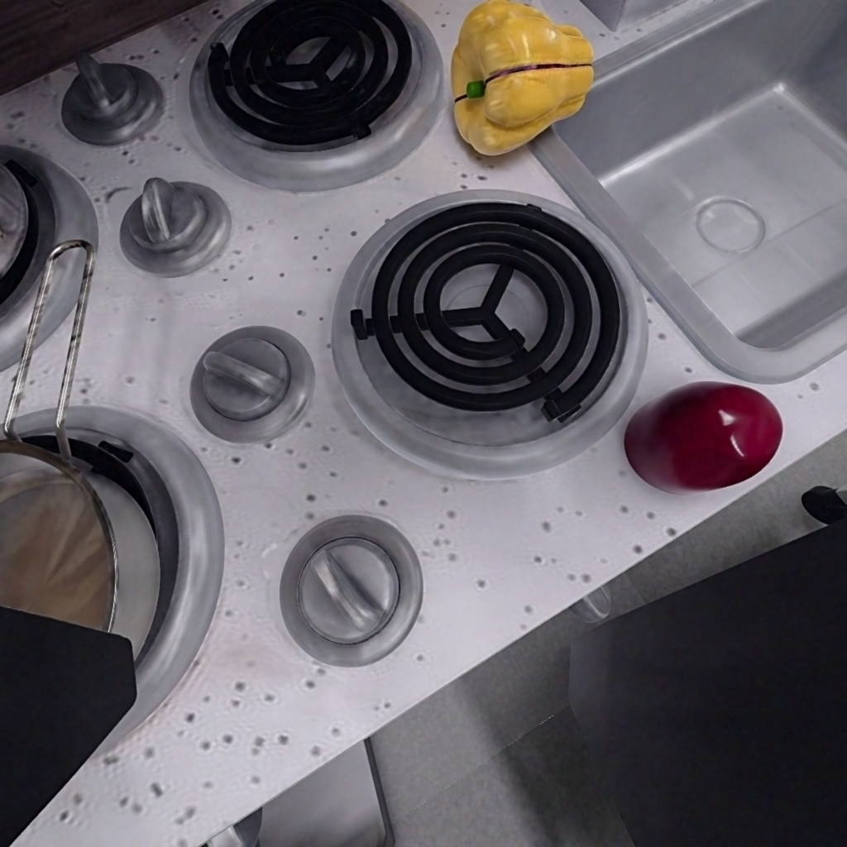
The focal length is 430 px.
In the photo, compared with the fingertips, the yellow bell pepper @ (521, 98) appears higher.
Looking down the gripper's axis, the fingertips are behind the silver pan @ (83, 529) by 7.9 cm.
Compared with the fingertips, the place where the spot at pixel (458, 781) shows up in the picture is lower.
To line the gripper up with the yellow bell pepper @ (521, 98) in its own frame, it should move 5.1 cm right and 15.5 cm up.
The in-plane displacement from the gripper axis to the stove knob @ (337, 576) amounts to 1.7 cm left and 2.1 cm down.
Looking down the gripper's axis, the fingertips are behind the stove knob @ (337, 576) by 7.0 cm.
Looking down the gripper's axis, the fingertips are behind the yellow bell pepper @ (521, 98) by 12.2 cm.
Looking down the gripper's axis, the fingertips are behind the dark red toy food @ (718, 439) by 6.5 cm.
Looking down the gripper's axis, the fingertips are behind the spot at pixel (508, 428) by 10.2 cm.
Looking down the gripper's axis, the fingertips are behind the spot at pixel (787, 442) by 10.0 cm.
